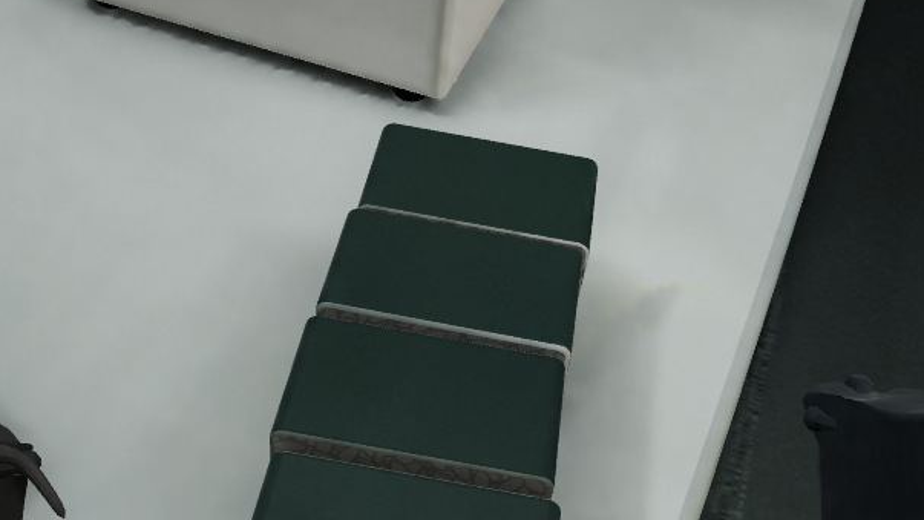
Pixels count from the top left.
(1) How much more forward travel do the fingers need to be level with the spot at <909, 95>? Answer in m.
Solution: 0.209 meters
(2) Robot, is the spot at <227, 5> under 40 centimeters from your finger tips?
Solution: yes
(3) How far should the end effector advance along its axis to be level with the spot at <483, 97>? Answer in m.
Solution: 0.179 meters
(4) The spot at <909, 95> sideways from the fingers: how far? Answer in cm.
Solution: right: 11.7 centimeters
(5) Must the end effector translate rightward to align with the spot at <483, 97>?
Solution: yes
